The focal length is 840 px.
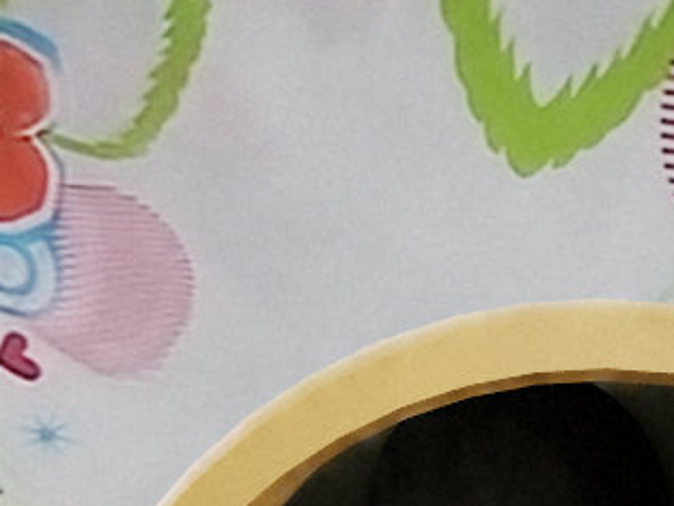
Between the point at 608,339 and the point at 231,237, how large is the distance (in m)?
0.13

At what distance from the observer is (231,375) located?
181 millimetres

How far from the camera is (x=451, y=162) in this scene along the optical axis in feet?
0.55

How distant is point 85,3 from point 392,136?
0.190ft

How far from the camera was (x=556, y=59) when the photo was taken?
0.16 metres

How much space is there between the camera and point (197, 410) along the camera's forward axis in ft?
0.60

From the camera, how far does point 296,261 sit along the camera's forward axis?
0.569 ft

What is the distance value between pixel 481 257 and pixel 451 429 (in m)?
0.04

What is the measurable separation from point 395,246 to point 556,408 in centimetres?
5.0

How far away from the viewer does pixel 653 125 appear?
6.50 inches

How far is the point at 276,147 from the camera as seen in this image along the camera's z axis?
0.545 ft

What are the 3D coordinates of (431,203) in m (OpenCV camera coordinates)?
(0.019, -0.010, 0.170)

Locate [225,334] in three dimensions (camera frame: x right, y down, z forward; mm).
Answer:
(-22, 17, 178)

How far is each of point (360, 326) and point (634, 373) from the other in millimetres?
136

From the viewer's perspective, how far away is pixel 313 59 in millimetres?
161

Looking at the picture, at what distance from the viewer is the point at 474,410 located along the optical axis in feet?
0.47

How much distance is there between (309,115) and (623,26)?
0.06 meters

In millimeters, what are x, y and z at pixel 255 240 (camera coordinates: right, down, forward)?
(-15, -2, 172)
